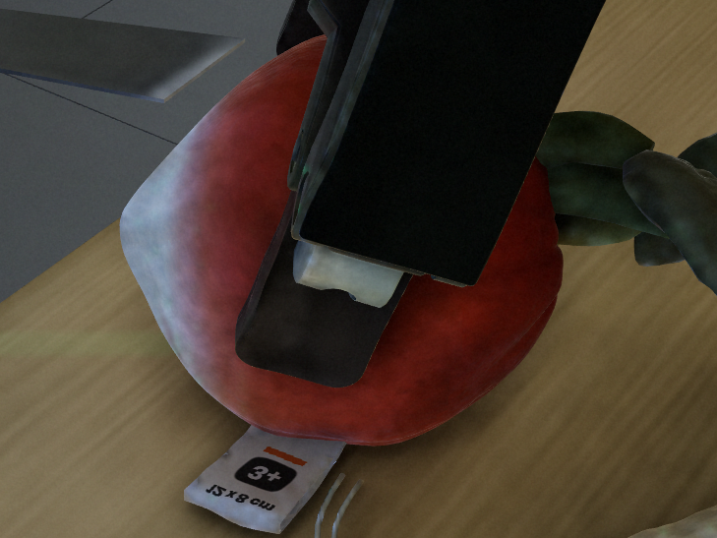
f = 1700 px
Input: Tell me the distance from the camera to pixel (345, 13). (Unit: mm)
Output: approx. 246 mm
Input: Tell me the distance from the camera to pixel (620, 240). (Unit: mm)
Output: approx. 326 mm
Input: Tell me the distance from the camera to pixel (432, 120). (Unit: mm)
Output: approx. 217 mm
Input: Tell me the distance from the camera to pixel (112, 383). (Unit: mm)
Output: approx. 336 mm
Input: Tell me the distance from the camera to pixel (166, 426). (Unit: mm)
Output: approx. 327 mm
